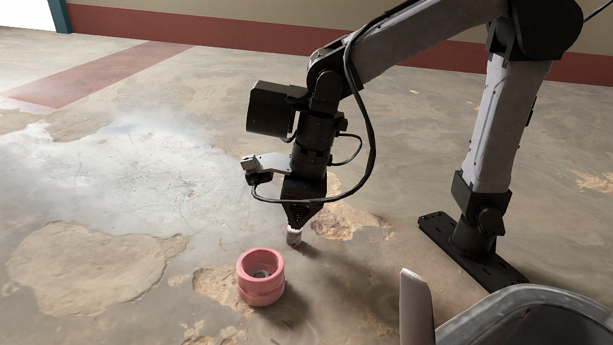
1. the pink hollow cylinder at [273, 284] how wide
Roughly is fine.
0.07 meters
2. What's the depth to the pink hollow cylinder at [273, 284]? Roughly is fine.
0.47 meters
